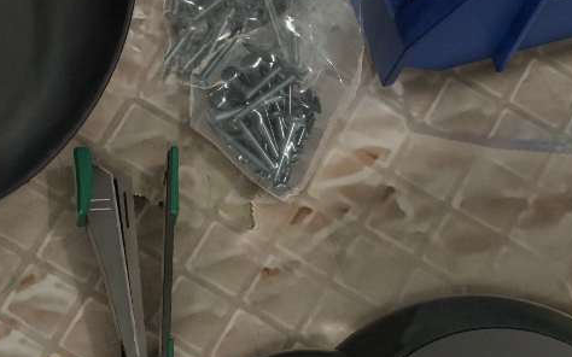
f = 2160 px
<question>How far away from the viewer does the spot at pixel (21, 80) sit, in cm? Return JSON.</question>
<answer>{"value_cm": 79.8}</answer>
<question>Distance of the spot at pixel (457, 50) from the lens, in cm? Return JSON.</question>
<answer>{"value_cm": 80.9}</answer>
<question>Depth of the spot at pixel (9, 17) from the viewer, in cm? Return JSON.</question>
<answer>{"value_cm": 80.5}</answer>
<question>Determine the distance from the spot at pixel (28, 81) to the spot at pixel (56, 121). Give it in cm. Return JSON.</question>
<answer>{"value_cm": 3.0}</answer>
